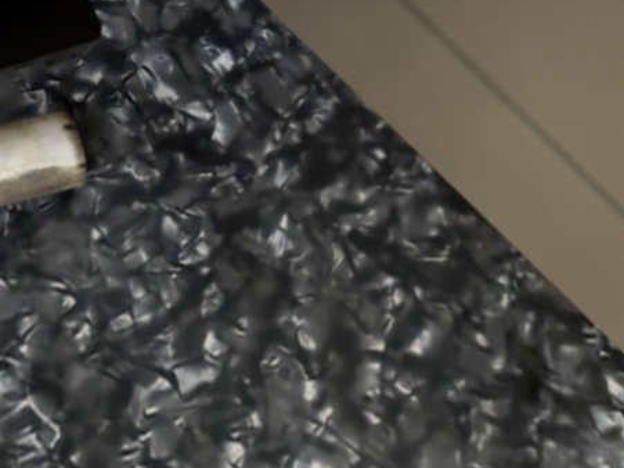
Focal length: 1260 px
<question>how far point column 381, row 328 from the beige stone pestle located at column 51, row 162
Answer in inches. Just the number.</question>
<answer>7.0</answer>
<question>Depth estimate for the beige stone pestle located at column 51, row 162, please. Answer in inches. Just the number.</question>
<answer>21.7</answer>
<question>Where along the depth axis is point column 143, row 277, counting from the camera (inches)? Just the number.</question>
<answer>23.0</answer>
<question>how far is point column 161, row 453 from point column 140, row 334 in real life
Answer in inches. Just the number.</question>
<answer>2.2</answer>
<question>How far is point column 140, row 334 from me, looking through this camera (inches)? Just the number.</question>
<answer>22.8</answer>
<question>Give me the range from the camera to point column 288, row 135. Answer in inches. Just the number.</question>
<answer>24.5</answer>
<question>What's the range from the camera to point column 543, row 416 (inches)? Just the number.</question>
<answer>24.6</answer>
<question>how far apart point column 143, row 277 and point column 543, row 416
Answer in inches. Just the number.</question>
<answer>8.2</answer>
